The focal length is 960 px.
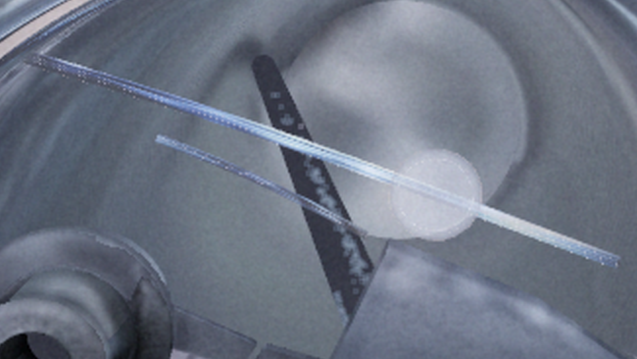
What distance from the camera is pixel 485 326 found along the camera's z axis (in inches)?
2.29

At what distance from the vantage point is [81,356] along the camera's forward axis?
59 millimetres

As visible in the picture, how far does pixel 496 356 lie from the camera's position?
2.31 inches

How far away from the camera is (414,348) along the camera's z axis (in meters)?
0.059

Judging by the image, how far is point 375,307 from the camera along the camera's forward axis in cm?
5.9
